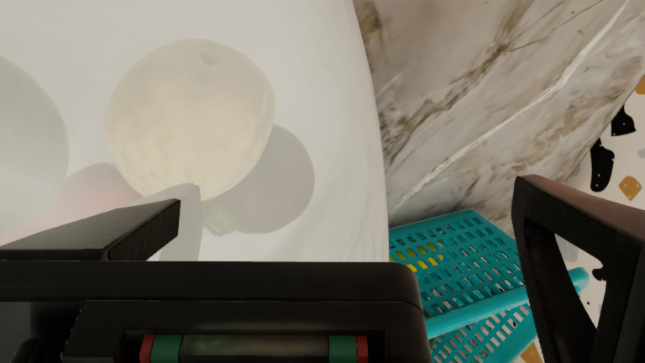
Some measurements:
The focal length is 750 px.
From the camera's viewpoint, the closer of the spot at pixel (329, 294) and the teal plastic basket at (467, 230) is the spot at pixel (329, 294).
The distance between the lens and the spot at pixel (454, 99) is 0.491 m.
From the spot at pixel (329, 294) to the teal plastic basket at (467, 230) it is 0.513 m.
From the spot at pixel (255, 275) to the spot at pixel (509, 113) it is 0.465 m.
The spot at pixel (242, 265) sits 0.111 m from the camera.
